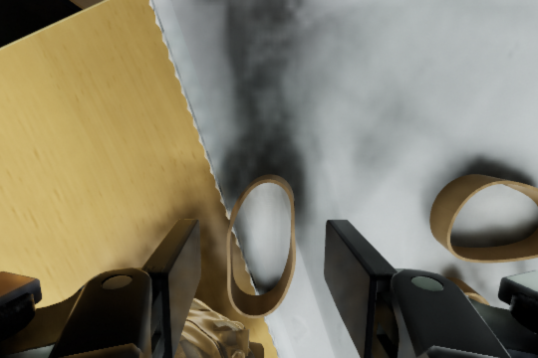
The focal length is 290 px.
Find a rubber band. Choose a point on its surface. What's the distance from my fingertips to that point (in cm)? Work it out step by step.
Where the fingertips would meet: at (262, 246), depth ≈ 10.2 cm
Rubber band: at (442, 216), depth ≈ 11.4 cm
Forward = object depth - fingertip depth = 11.4 - 10.2 = 1.2 cm
Right of the fingertips ≈ 7.0 cm
Down from the fingertips ≈ -0.9 cm
Distance = sqrt(forward^2 + right^2 + down^2) = sqrt(1.2^2 + 7.0^2 + (-0.9)^2) = 7.2 cm
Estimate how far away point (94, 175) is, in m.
0.274
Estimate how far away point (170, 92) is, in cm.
26.0
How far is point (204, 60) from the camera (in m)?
0.102
